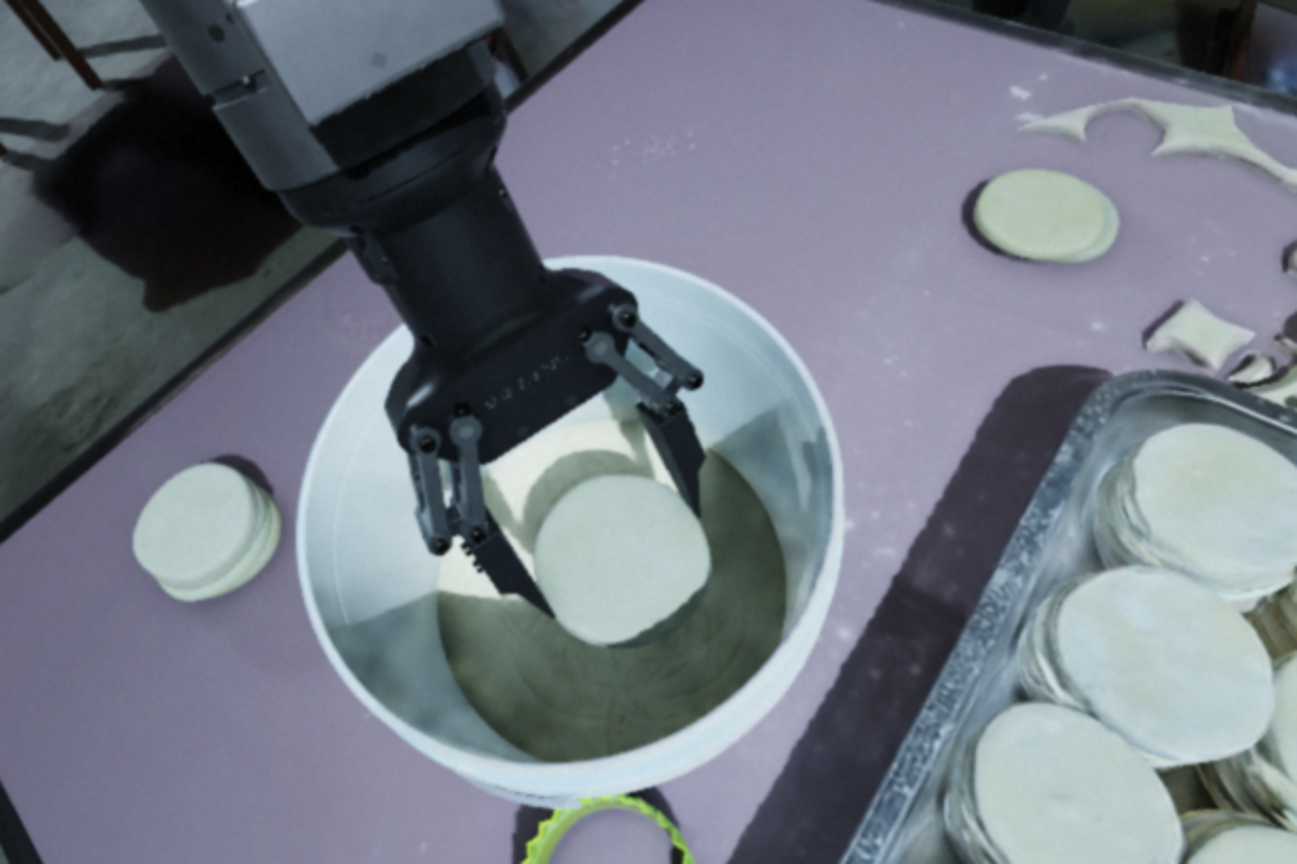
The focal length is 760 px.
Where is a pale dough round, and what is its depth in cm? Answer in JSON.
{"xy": [641, 586], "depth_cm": 30.7}
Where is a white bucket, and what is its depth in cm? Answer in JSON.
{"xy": [366, 584], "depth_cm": 31.3}
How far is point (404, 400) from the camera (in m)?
0.244
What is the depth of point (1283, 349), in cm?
43.1
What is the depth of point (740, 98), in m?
0.628
